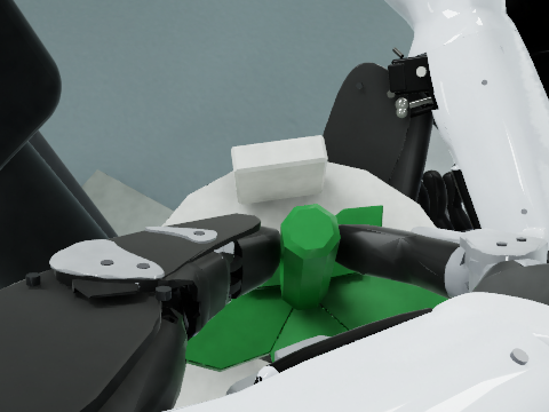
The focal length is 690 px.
The distance between the lens and pixel 270,393 is 0.07 meters.
Measured from the camera, pixel 196,97 is 1.73 meters away.
Pixel 296,5 and pixel 270,393 sit about 1.86 meters from each other.
Pixel 329,234 lies at roughly 0.14 meters from the camera.
